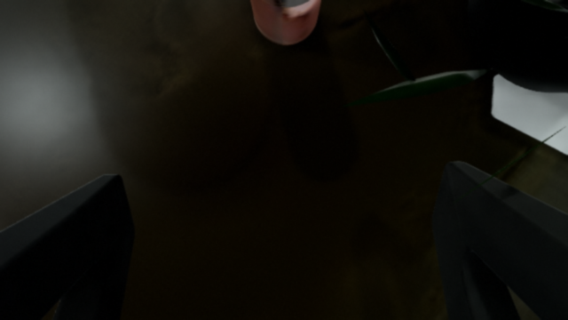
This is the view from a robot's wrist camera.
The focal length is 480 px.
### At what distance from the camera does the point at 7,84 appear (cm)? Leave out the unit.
18.8

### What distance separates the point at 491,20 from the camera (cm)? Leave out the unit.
15.9

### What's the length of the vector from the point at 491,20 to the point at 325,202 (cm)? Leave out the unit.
8.6

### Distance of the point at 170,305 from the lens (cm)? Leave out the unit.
18.6

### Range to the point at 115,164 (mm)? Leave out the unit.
187

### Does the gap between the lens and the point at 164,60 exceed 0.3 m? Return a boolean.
False

